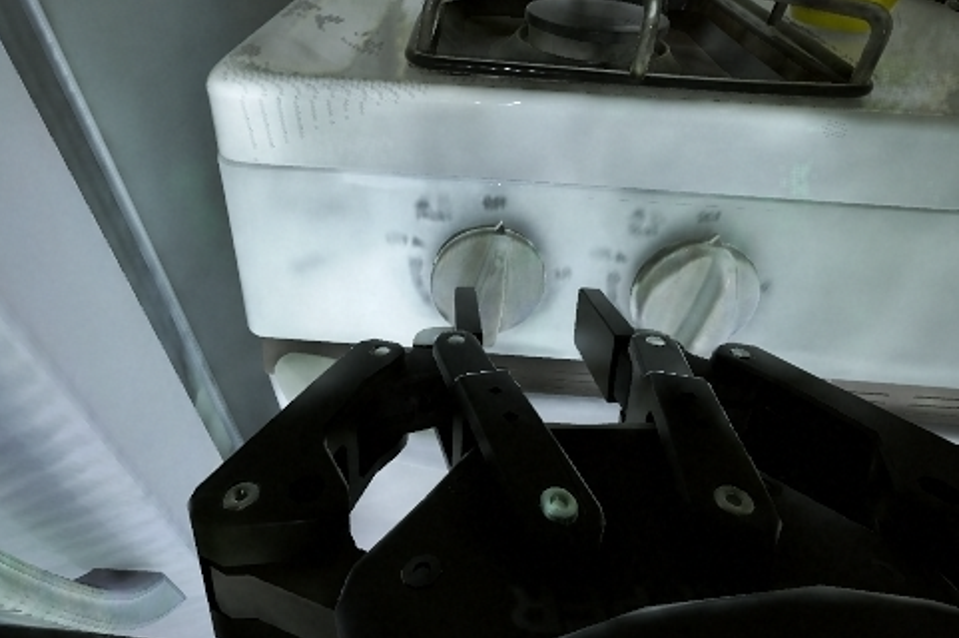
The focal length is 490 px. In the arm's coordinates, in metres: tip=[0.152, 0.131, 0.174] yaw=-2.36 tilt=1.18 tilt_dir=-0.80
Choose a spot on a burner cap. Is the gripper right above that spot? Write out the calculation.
Burner cap: at (593, 14)
Where the gripper would land: (497, 440)
Gap right in the image ≈ 0.061 m
Gap up in the image ≈ 0.198 m
Image right, in the arm's axes = (cos(yaw), sin(yaw)) = (cos(-2.36), sin(-2.36)) = (-0.710, -0.704)
Image up, in the arm's axes = (-sin(yaw), cos(yaw)) = (0.704, -0.710)
Move = gap right × image right + gap up × image up = 0.061 × (-0.710, -0.704) + 0.198 × (0.704, -0.710) = (0.096, -0.184) m
Target = tip + move = (0.152, 0.131) + (0.096, -0.184) = (0.248, -0.053) m
Distance to move = √(0.096² + (-0.184)²) = 0.208 m
Lined up (within 0.02 m)? 0.208 ≥ 0.02, so no
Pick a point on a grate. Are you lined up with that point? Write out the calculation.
Grate: at (413, 52)
Where the gripper would land: (497, 440)
Gap right in the image ≈ -0.042 m
Gap up in the image ≈ 0.121 m
Image right, in the arm's axes = (cos(yaw), sin(yaw)) = (cos(-2.36), sin(-2.36)) = (-0.710, -0.704)
Image up, in the arm's axes = (-sin(yaw), cos(yaw)) = (0.704, -0.710)
Move = gap right × image right + gap up × image up = -0.042 × (-0.710, -0.704) + 0.121 × (0.704, -0.710) = (0.115, -0.056) m
Target = tip + move = (0.152, 0.131) + (0.115, -0.056) = (0.267, 0.075) m
Distance to move = √(0.115² + (-0.056)²) = 0.128 m
Lined up (within 0.02 m)? 0.128 ≥ 0.02, so no
